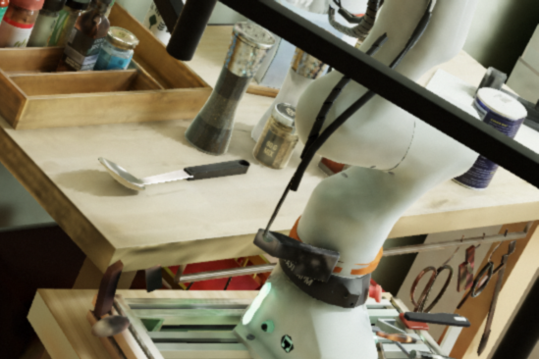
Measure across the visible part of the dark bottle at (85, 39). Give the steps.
Physical size: about 5.1 cm
Edge pixels: (71, 33), (103, 46)
Size in the image = sqrt((103 - 71)^2 + (46 - 33)^2) = 35 px
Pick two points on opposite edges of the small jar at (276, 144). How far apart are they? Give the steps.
Physical size: about 5.3 cm
Edge pixels: (260, 136), (292, 152)
Size in the image = sqrt((292 - 260)^2 + (152 - 136)^2) = 36 px
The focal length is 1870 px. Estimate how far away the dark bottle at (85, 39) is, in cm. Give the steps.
Depth = focal length * physical size / size in the image = 1870 * 5.1 / 35 = 272.5 cm
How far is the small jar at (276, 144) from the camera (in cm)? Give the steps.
Depth = focal length * physical size / size in the image = 1870 * 5.3 / 36 = 275.3 cm
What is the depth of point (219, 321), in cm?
246.7
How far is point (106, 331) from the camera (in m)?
2.305
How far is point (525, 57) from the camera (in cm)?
362.6
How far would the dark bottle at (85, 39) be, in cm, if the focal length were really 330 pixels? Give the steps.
Depth = focal length * physical size / size in the image = 330 * 5.1 / 35 = 48.1 cm
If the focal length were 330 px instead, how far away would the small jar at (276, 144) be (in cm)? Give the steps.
Depth = focal length * physical size / size in the image = 330 * 5.3 / 36 = 48.6 cm
